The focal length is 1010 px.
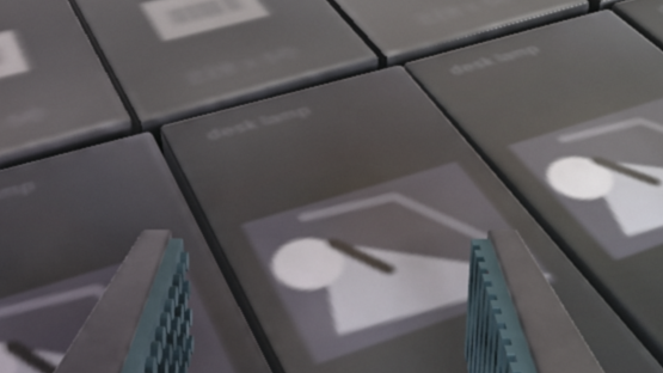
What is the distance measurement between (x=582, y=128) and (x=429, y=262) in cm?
6.8

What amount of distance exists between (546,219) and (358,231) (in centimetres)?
4.6

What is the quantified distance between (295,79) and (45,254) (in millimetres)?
91

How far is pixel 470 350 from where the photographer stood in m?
0.166

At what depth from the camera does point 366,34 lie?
12.13 inches

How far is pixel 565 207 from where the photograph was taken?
0.248 meters

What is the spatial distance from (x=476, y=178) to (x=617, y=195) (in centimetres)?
3.5

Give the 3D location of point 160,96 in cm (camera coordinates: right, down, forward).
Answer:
(-4.8, -2.5, 28.4)

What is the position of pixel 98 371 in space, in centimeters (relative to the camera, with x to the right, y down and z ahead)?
(-2.9, 2.3, 12.5)

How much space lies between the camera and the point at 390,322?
0.220 m

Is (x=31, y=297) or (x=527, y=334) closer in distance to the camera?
(x=527, y=334)

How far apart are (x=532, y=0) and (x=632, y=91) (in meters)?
0.054

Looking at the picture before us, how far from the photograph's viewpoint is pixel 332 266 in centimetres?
23.3

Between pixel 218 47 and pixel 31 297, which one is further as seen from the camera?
pixel 218 47

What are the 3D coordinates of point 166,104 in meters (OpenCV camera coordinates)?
(-0.046, -0.023, 0.281)

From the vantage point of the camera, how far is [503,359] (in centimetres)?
13.4

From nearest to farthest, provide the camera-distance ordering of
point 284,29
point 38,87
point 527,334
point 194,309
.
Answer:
point 527,334
point 194,309
point 38,87
point 284,29

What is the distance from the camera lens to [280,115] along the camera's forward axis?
27.7 centimetres

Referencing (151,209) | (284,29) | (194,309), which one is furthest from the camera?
(284,29)

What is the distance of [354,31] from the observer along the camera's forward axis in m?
0.309

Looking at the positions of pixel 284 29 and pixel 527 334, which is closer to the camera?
pixel 527 334

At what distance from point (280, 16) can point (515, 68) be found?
0.076 meters

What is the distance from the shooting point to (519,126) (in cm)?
27.3
